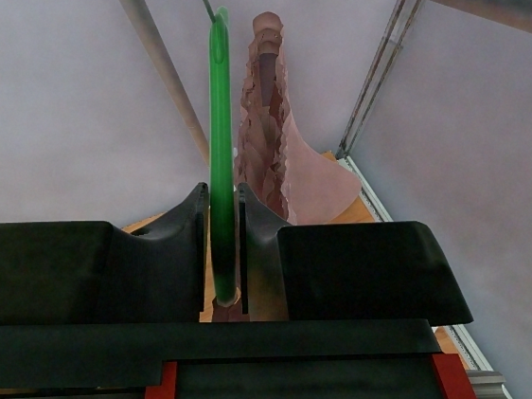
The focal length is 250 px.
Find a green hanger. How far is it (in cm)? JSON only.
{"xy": [221, 29], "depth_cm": 14.7}
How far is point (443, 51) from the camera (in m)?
0.376
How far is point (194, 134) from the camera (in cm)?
37.4
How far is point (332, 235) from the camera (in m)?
0.032
